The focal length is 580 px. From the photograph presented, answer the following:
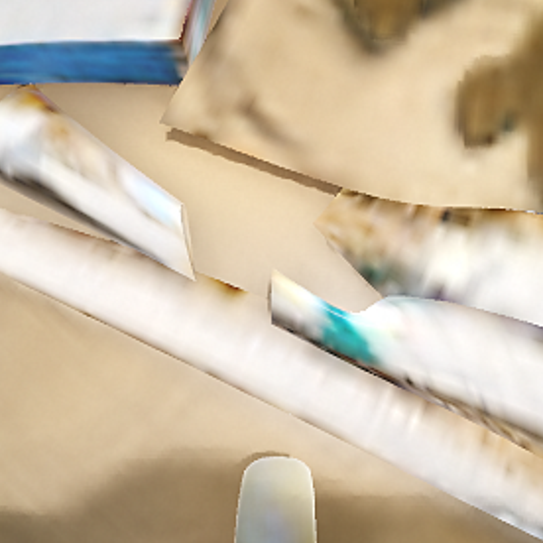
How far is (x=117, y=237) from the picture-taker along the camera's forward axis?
0.168 meters

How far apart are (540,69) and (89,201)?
13.9 cm

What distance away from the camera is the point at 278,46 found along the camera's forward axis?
0.155m

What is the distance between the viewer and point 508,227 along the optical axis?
6.25 inches

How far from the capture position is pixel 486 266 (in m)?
0.154

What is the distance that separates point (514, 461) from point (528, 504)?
0.014m

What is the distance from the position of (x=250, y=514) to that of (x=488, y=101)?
0.437 ft

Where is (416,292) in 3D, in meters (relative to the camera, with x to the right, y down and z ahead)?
(0.040, 0.005, 0.157)

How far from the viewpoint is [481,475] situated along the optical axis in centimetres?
15.0

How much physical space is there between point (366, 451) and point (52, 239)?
11.3 cm

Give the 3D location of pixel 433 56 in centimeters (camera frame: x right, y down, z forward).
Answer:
(4.6, -6.5, 15.9)

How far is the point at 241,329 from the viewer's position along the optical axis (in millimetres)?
163

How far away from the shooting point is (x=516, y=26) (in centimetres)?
15.5

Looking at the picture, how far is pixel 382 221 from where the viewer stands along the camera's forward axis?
0.162 m
